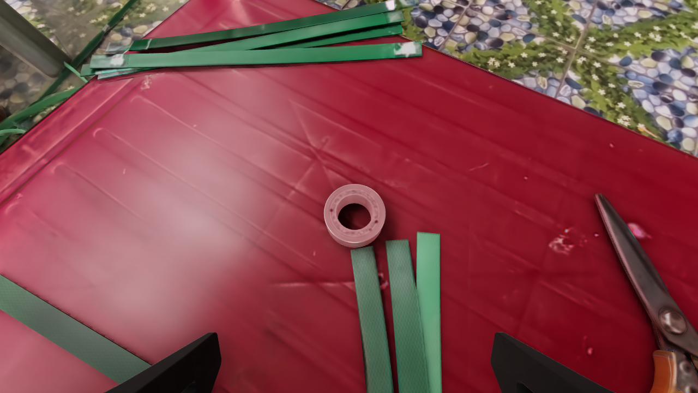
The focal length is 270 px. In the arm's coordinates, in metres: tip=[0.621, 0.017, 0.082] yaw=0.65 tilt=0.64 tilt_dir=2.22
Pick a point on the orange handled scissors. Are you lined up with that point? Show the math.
Orange handled scissors: pixel (677, 367)
Going straight down, the gripper lands at: (353, 326)
Error right in the image ~ 0.182 m
Error up in the image ~ -0.019 m
Image right, in the arm's axes = (cos(yaw), sin(yaw)) = (cos(0.65), sin(0.65)) = (0.796, 0.605)
Image up, in the arm's axes = (-sin(yaw), cos(yaw)) = (-0.605, 0.796)
Move = error right * image right + error up * image up = 0.182 * (0.796, 0.605) + (-0.019) * (-0.605, 0.796) = (0.156, 0.095) m
New position = tip + move = (0.621, 0.017) + (0.156, 0.095) = (0.777, 0.112) m
Distance to move = sqrt(0.156**2 + 0.095**2) = 0.183 m
Lined up (within 0.02 m)? 0.183 >= 0.02, so no
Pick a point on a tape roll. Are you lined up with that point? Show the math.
Tape roll: pixel (347, 197)
Going straight down, the gripper lands at: (353, 326)
Error right in the image ~ -0.004 m
Error up in the image ~ 0.082 m
Image right, in the arm's axes = (cos(yaw), sin(yaw)) = (cos(0.65), sin(0.65)) = (0.796, 0.605)
Image up, in the arm's axes = (-sin(yaw), cos(yaw)) = (-0.605, 0.796)
Move = error right * image right + error up * image up = -0.004 * (0.796, 0.605) + 0.082 * (-0.605, 0.796) = (-0.053, 0.063) m
New position = tip + move = (0.621, 0.017) + (-0.053, 0.063) = (0.568, 0.080) m
Distance to move = sqrt((-0.053)**2 + 0.063**2) = 0.082 m
Lined up (within 0.02 m)? 0.082 >= 0.02, so no
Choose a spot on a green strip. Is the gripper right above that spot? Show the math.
Green strip: pixel (161, 60)
Going straight down, the gripper lands at: (353, 326)
Error right in the image ~ -0.174 m
Error up in the image ~ 0.219 m
Image right, in the arm's axes = (cos(yaw), sin(yaw)) = (cos(0.65), sin(0.65)) = (0.796, 0.605)
Image up, in the arm's axes = (-sin(yaw), cos(yaw)) = (-0.605, 0.796)
Move = error right * image right + error up * image up = -0.174 * (0.796, 0.605) + 0.219 * (-0.605, 0.796) = (-0.271, 0.069) m
New position = tip + move = (0.621, 0.017) + (-0.271, 0.069) = (0.350, 0.086) m
Distance to move = sqrt((-0.271)**2 + 0.069**2) = 0.280 m
Lined up (within 0.02 m)? 0.280 >= 0.02, so no
